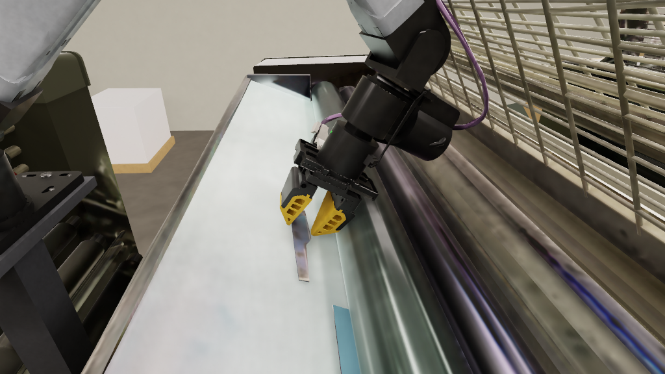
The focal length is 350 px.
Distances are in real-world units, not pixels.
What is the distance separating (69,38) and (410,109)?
31.2 cm

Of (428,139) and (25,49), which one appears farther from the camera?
(428,139)

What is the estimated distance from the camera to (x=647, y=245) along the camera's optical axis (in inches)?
10.21

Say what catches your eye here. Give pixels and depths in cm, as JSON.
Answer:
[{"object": "long flat blade", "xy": [303, 274], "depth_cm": 37.7}, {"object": "machine guard", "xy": [627, 119], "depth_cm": 21.3}]

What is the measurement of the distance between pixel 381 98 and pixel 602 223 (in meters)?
0.230

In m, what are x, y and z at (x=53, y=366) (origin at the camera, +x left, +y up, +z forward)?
(0.310, -0.199, 0.387)

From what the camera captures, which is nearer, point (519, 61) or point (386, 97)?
point (519, 61)

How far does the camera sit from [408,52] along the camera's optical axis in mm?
333

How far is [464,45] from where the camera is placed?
0.325 m

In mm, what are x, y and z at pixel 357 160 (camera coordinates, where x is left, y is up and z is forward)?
(-28, 30, 385)

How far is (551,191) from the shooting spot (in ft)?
1.231

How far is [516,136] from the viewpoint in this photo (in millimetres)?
385

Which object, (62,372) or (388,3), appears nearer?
(388,3)

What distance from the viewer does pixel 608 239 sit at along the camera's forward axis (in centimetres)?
31.1

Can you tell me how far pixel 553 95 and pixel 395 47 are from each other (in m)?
0.260

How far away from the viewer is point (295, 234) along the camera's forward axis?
435 mm

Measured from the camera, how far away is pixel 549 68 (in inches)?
10.55

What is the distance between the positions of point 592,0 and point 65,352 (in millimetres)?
612
